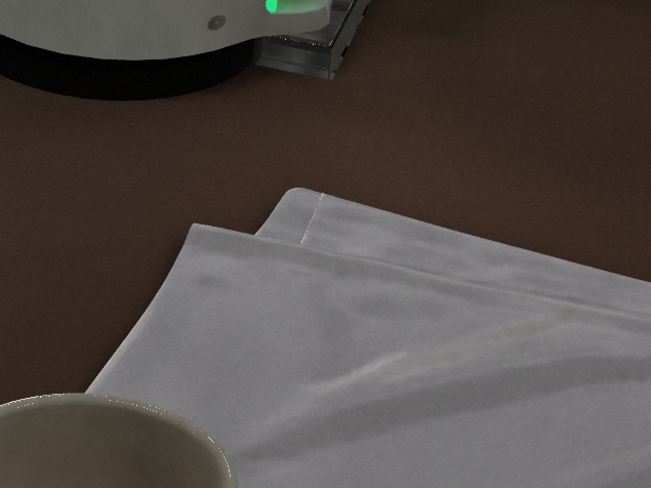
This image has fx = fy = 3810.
(1) the depth at pixel (314,173)? No need to be exact.
Solution: roughly 5 feet
(2) How much distance separates the camera from pixel (294,153)? No need to be exact.
Solution: roughly 5 feet
(3) Estimate the distance between the camera and pixel (181,313). No need to be exact.
Solution: roughly 5 feet
(4) depth check: pixel (195,262) vs pixel (1,484), which is farther
Solution: pixel (195,262)
(5) Say the depth of pixel (293,431). No need to be exact.
Solution: roughly 4 feet
(6) Quick one: depth of pixel (514,165)? No need to be exact.
Solution: roughly 5 feet
